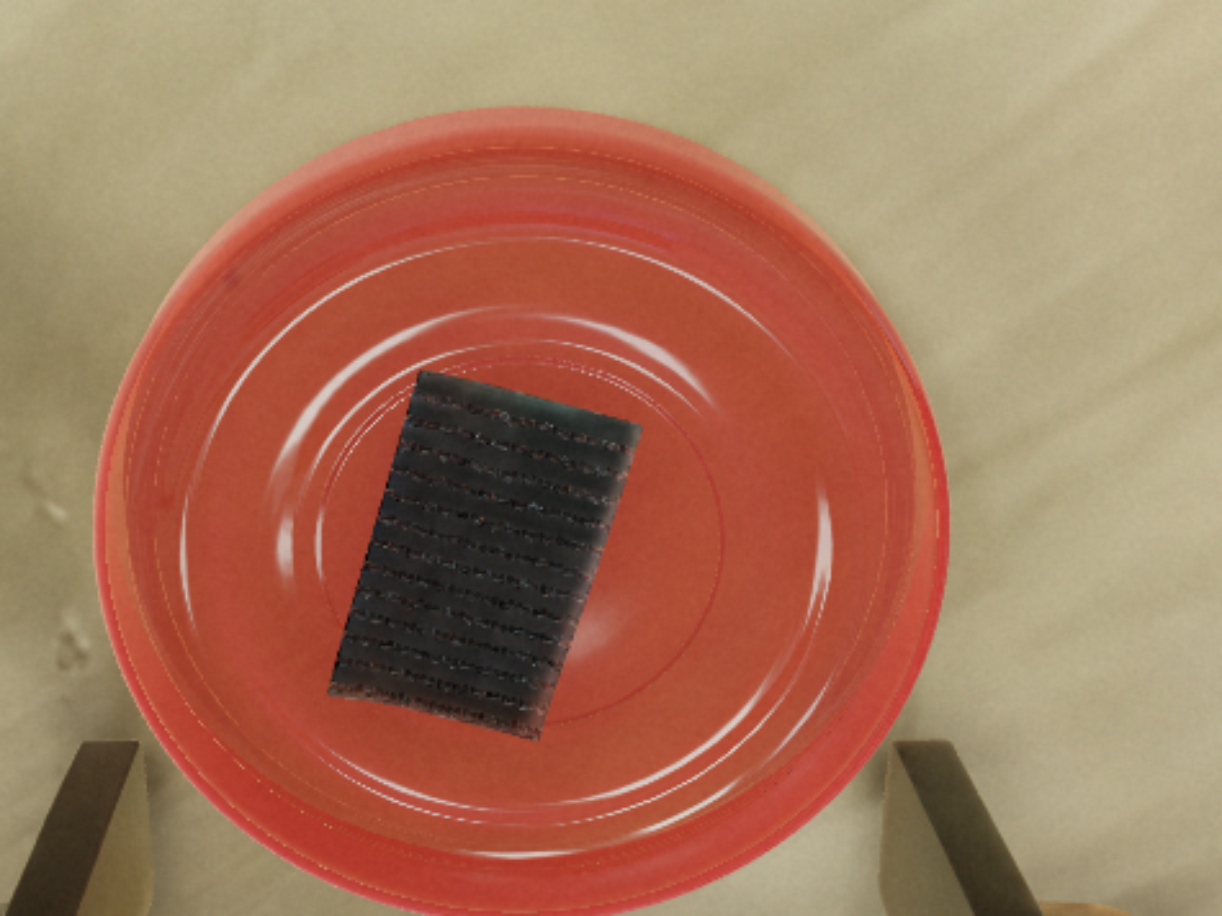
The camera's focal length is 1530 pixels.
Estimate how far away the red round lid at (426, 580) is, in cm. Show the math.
True size ~ 9.0 cm
Endpoints: (167, 753), (868, 285)
Size in the image = sqrt((868 - 167)**2 + (753 - 285)**2) = 843 px
Depth = focal length * true size / size in the image = 1530 * 9.0 / 843 = 16.3 cm
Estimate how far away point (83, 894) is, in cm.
15.0
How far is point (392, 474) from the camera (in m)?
0.162
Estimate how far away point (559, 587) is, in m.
0.165
